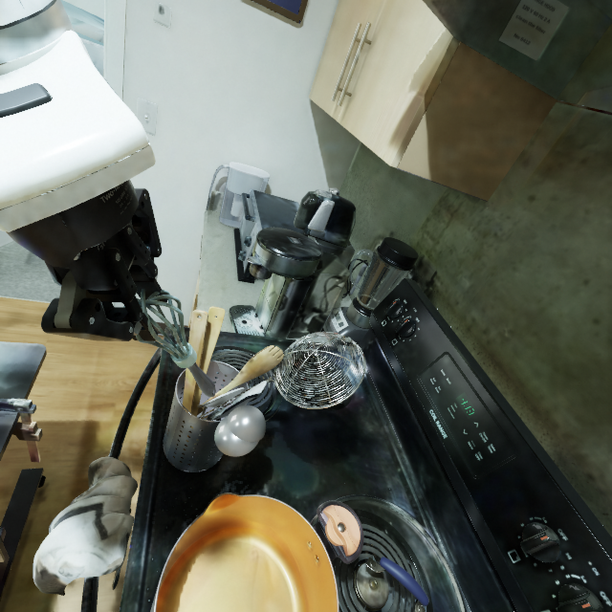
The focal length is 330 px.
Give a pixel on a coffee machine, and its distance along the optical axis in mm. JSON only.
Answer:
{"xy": [303, 302], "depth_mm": 989}

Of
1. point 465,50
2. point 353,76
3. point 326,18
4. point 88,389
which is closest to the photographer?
point 465,50

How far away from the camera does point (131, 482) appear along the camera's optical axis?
63.2 centimetres

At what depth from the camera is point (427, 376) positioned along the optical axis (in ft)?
2.516

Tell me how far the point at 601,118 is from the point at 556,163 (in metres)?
0.095

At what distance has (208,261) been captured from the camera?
49.54 inches

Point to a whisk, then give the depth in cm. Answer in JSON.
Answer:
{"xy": [181, 355], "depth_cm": 36.4}

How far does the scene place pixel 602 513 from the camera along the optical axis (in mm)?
543

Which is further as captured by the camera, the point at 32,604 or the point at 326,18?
the point at 326,18

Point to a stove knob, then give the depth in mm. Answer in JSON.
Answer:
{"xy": [546, 551], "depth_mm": 494}

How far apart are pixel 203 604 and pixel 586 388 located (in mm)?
708

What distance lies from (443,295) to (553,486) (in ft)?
1.699

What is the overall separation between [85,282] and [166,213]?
1.532 m

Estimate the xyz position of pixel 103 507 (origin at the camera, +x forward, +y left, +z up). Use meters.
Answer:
(0.575, 0.347, -0.346)

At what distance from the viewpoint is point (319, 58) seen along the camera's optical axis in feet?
4.328

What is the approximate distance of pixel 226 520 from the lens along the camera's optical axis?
0.526 m

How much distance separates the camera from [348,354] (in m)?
1.053

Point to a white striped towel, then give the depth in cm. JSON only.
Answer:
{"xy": [100, 508], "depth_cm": 57.2}

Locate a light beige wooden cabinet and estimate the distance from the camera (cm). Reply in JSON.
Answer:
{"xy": [391, 51], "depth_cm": 80.1}

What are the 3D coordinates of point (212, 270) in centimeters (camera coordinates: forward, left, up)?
(122.4, 34.1, 13.1)

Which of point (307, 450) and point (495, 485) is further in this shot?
point (307, 450)

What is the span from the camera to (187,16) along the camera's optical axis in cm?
116.6
